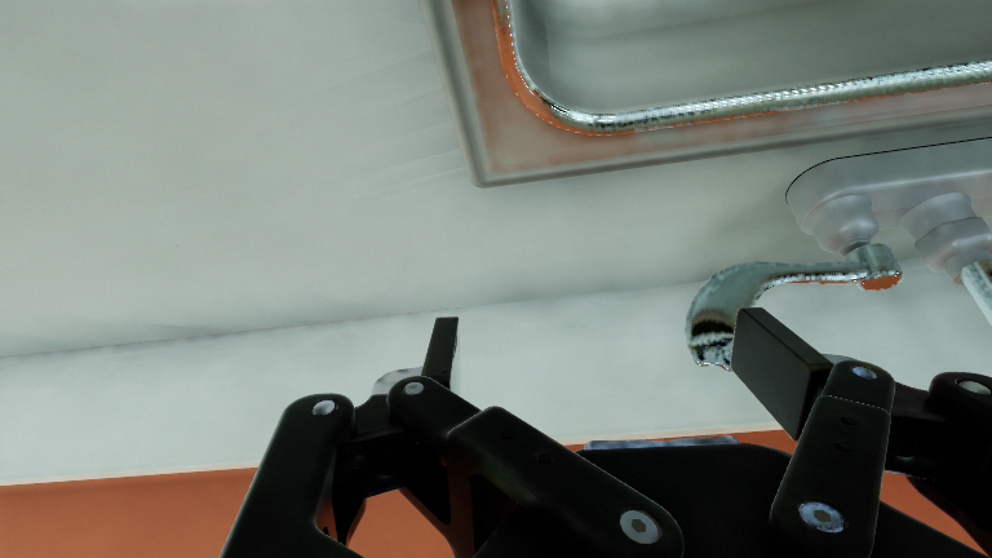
Would a move to the left bring the gripper in line with the faucet handle @ x=718, y=320?
[a] Yes
[b] No
Answer: b
Required end-effector translation to the spot at x=478, y=109?
[a] right by 1 inch, up by 3 inches, forward by 4 inches
[b] right by 1 inch, down by 3 inches, forward by 4 inches
[c] left by 1 inch, down by 3 inches, forward by 4 inches
[d] left by 1 inch, up by 3 inches, forward by 4 inches
Answer: d
what sideways move puts the gripper in line with the spot at x=361, y=164?
[a] left by 4 inches
[b] right by 4 inches
Answer: a
Report the distance the faucet handle @ x=718, y=320 lies ahead of the fingertips along the gripper's heading.
[a] 5 inches
[b] 3 inches
[c] 2 inches
Answer: c
Exercise: find the lateral displacement from the fingertips to the spot at x=869, y=261.
[a] left by 6 inches
[b] right by 6 inches
Answer: b
How far forward, along the gripper's axis, is the spot at x=869, y=261 from the tips of the jaws?
[a] 11 inches
[b] 3 inches
[c] 1 inch
[d] 6 inches
Answer: b
fingertips to the spot at x=361, y=164, forward component along the approach axis only?
[a] 7 inches
[b] 5 inches
Answer: b
